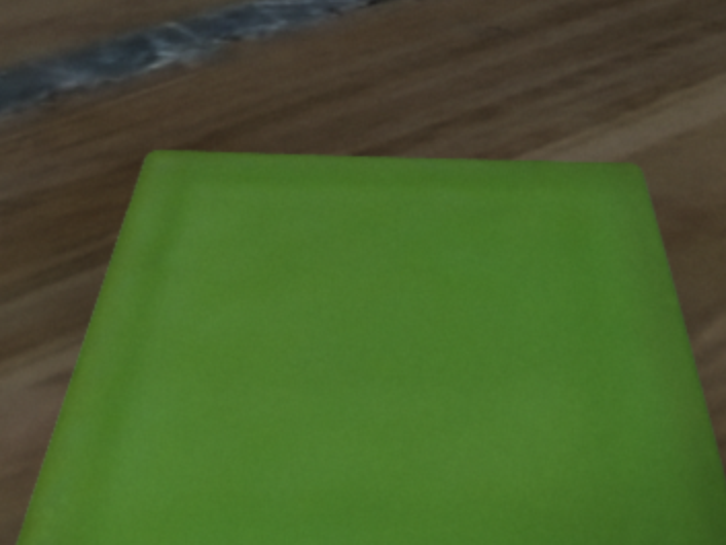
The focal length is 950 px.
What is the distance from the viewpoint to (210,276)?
9.1 cm

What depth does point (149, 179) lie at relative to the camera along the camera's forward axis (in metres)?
0.101

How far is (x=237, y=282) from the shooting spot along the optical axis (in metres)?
0.091

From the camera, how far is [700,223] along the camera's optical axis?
0.574 ft

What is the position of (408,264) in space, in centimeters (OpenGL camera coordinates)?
(0.4, 0.1, -9.2)

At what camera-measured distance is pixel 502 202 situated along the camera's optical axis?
0.323 ft

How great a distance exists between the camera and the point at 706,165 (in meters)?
0.186

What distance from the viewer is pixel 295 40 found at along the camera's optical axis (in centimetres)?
21.8

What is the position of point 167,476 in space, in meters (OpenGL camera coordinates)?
(-0.015, -0.016, -0.076)

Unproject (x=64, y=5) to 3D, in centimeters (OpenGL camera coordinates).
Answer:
(-7.3, 6.6, -22.9)

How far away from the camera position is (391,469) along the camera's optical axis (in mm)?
76

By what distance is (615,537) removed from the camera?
7.2cm
